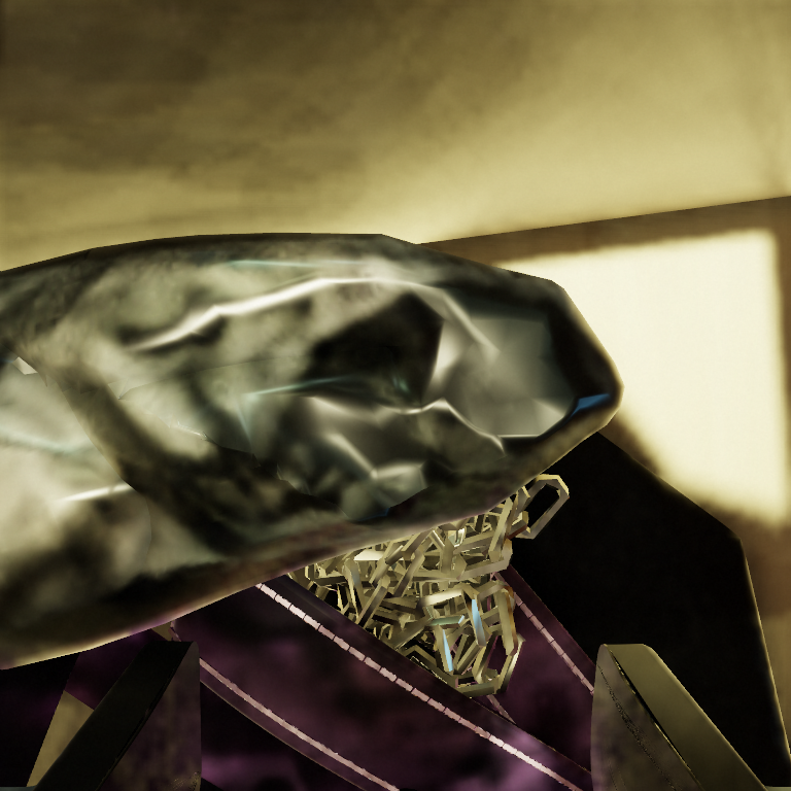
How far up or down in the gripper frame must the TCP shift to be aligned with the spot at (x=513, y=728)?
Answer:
Go 20mm down.
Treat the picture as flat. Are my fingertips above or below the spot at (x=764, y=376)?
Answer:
The fingertips appear below the spot at (x=764, y=376) in the picture.
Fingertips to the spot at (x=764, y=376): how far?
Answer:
Around 121mm to the spot at (x=764, y=376).
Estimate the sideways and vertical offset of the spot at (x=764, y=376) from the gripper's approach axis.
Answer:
Go 86mm right and 38mm up.
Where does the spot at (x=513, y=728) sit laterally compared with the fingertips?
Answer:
About 20mm right, I think.
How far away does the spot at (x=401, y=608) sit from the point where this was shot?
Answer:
Looks like 143mm.
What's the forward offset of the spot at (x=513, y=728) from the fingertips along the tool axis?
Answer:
26mm forward.
